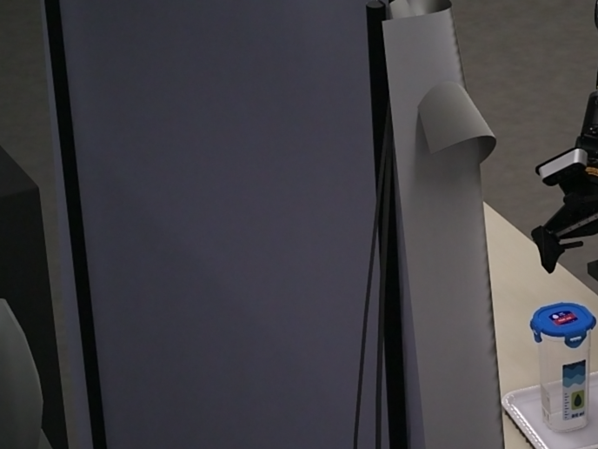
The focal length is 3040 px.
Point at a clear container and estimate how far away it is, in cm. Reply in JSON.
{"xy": [554, 363], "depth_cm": 431.1}
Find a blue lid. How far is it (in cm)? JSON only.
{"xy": [554, 322], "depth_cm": 430.5}
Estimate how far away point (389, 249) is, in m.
3.502
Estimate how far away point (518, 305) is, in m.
4.704
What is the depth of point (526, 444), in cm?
435.3
